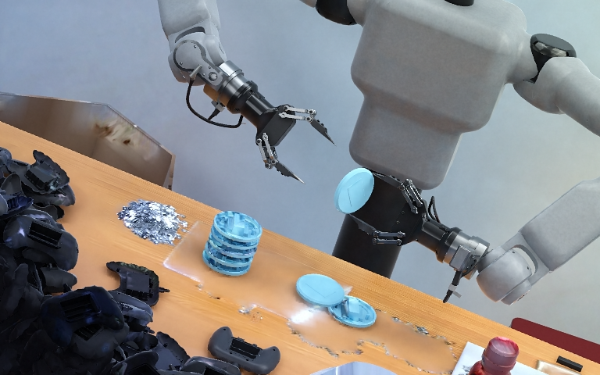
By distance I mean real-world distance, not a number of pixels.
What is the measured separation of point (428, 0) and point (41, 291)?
1.017 meters

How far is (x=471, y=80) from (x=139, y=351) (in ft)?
3.053

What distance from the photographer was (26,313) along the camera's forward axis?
3.107m

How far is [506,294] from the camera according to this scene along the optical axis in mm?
3518

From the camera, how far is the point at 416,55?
149.74 inches

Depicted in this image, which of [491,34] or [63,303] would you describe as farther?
[491,34]

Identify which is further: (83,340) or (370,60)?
(370,60)

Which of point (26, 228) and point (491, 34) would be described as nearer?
point (26, 228)

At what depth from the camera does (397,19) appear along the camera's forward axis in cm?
378.3

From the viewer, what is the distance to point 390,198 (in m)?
3.986

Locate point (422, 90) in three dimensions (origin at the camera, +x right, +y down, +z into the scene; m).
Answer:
(0.232, -0.185, 3.829)

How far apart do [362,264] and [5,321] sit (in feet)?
3.640

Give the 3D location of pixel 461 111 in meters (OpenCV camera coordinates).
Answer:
(0.306, -0.145, 3.825)

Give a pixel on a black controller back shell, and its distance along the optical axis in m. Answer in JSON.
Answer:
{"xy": [247, 358], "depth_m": 3.386}

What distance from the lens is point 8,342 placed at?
3.129 metres

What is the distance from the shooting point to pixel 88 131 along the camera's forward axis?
14.319 ft

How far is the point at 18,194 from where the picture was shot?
3226 mm

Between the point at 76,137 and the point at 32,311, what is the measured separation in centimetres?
129.8

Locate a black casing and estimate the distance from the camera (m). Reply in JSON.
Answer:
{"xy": [101, 307], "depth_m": 3.095}
